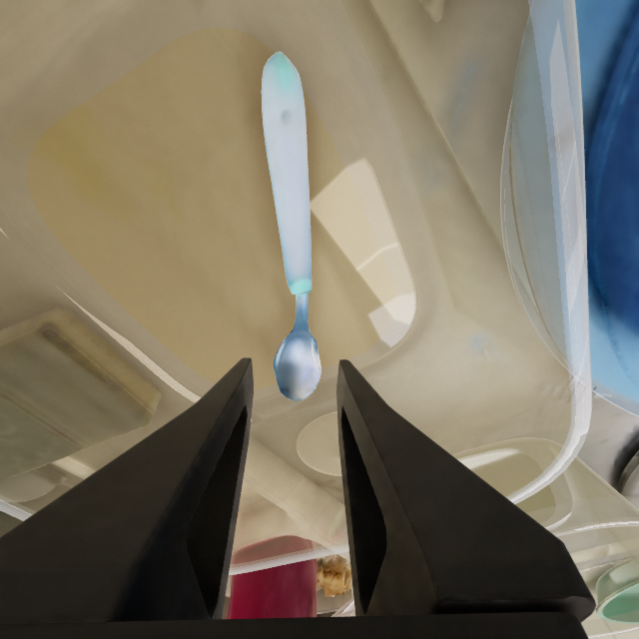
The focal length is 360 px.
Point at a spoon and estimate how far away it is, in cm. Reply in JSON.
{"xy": [299, 352], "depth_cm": 18.4}
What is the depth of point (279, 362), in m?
0.180
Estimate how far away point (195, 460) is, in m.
0.061
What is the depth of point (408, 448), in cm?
6.6
